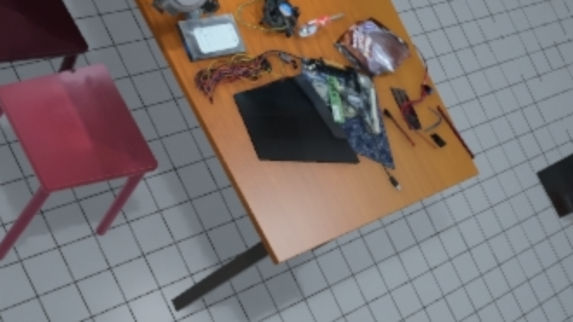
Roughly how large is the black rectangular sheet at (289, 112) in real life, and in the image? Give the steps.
Real size ≈ 22.1 cm
Endpoints: (276, 79), (309, 162)
Apparent size = √((309 − 276)² + (162 − 79)²) = 89 px
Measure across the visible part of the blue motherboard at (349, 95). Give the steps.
Real size ≈ 31.3 cm
Endpoints: (324, 57), (392, 158)
Apparent size = √((392 − 324)² + (158 − 57)²) = 122 px
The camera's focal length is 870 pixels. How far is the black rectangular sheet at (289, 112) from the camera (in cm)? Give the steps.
Distance from the camera = focal length × real size ÷ apparent size = 870 × 22.1 ÷ 89 = 216.0 cm
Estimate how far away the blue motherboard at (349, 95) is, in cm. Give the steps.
Distance from the camera = focal length × real size ÷ apparent size = 870 × 31.3 ÷ 122 = 223.2 cm
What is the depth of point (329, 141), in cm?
216.4
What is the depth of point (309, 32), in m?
2.210
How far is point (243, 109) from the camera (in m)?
2.049
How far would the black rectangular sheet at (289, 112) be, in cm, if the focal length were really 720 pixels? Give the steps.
Distance from the camera = focal length × real size ÷ apparent size = 720 × 22.1 ÷ 89 = 178.8 cm
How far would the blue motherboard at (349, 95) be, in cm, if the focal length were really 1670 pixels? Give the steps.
Distance from the camera = focal length × real size ÷ apparent size = 1670 × 31.3 ÷ 122 = 428.5 cm
